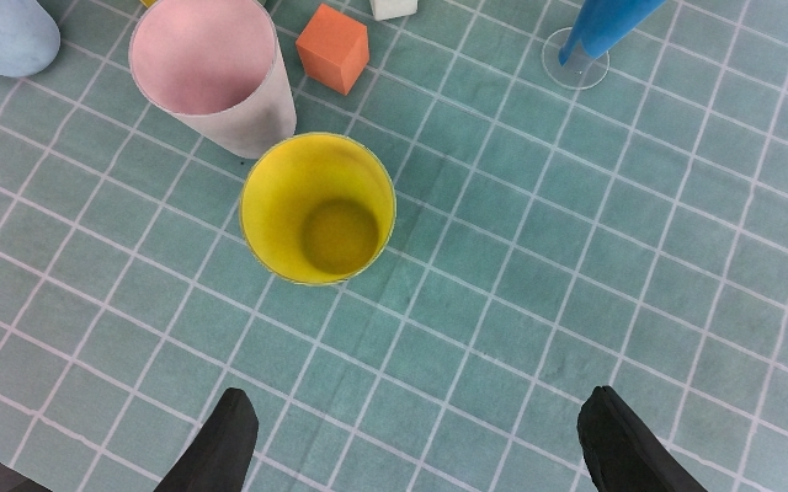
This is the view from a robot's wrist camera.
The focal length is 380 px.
The TCP must translate sideways to align with the blue cone at [582, 67], by 13.1 centimetres to the right.
In this image, the depth of the yellow cup at [315, 225] is roughly 26.3 centimetres.
The orange block at [335, 48] sits 22.7 centimetres from the gripper's fingertips.
To be level with the surface at [704, 238], the gripper must still advance 15.5 centimetres.
The fingertips would draw even with the blue cone at [582, 67] after a forward move of 23.5 centimetres.
The distance separating the surface at [259, 240] from the fingertips is 11.9 centimetres.
